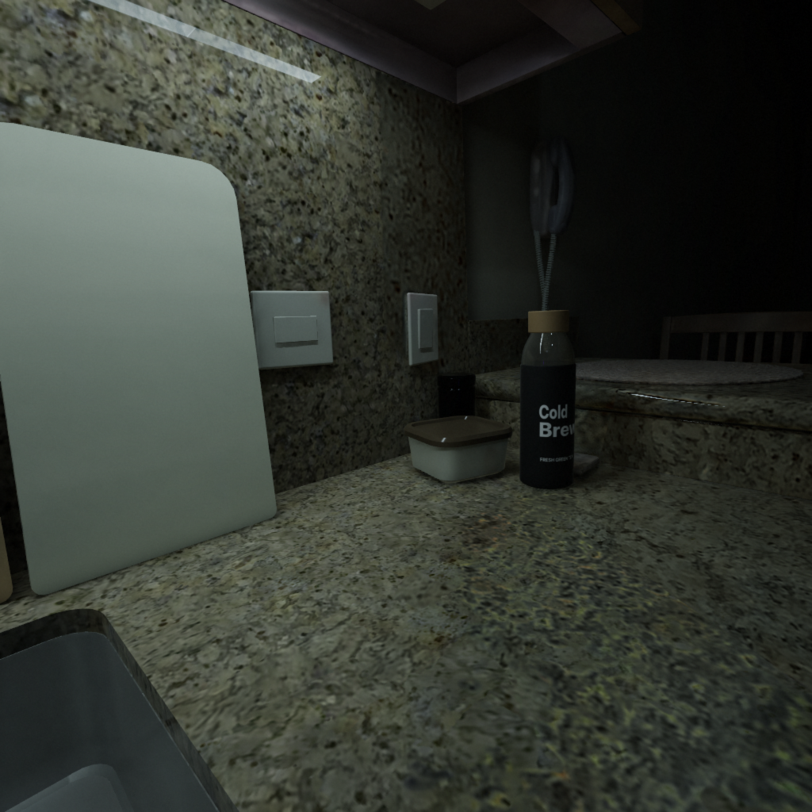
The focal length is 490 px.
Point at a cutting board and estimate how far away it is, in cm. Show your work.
Location: (112, 294)
Edge pixels: (99, 140), (153, 558)
Span in the image = sqrt((153 - 99)**2 + (558 - 140)**2) = 421 px
Physical span ~ 41.2 cm
Depth = focal length * physical span / span in the image = 490 * 41.2 / 421 = 48.0 cm
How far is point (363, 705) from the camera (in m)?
0.290
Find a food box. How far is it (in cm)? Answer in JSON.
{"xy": [457, 438], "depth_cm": 64.9}
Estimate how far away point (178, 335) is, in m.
0.513
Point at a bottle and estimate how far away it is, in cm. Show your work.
Location: (544, 467)
Edge pixels: (547, 489), (548, 333)
Span in the image = sqrt((548 - 547)**2 + (489 - 333)**2) = 156 px
Physical span ~ 20.1 cm
Depth = focal length * physical span / span in the image = 490 * 20.1 / 156 = 63.1 cm
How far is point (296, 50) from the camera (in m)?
0.617
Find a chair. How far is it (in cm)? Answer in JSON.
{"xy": [706, 322], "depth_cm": 150.5}
